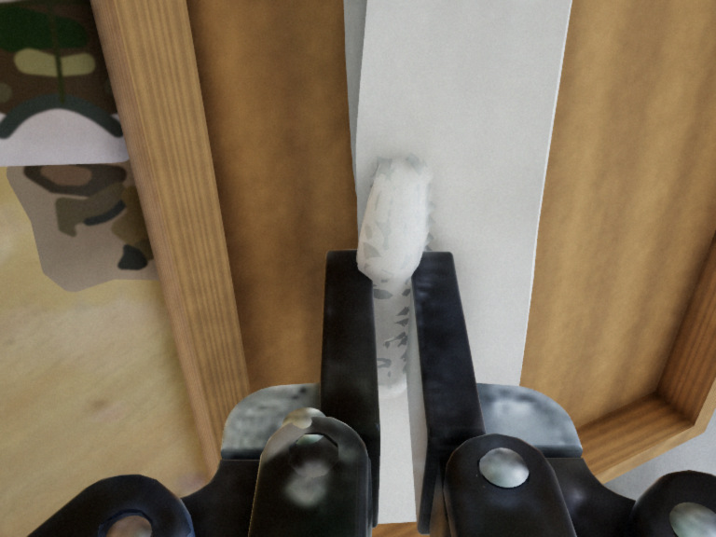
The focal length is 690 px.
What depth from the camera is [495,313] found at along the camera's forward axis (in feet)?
0.40

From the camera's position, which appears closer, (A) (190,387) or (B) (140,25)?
(B) (140,25)

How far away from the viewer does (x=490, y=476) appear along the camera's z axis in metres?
0.07

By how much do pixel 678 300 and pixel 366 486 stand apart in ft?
0.56

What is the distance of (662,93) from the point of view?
0.507 ft

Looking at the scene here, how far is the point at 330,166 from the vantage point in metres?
0.12

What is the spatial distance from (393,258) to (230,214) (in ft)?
0.11

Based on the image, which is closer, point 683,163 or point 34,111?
point 34,111

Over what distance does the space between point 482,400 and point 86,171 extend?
0.07 metres

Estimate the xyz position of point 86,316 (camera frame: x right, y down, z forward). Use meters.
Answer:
(-0.050, 0.009, 0.128)

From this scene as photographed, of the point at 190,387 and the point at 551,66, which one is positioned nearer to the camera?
the point at 551,66

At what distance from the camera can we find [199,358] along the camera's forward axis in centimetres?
11.2

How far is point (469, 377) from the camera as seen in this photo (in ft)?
0.29

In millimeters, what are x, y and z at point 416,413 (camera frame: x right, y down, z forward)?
(8, 20, 95)

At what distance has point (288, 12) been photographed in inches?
4.12

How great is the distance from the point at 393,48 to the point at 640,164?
96mm

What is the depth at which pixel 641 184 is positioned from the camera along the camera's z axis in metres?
0.17
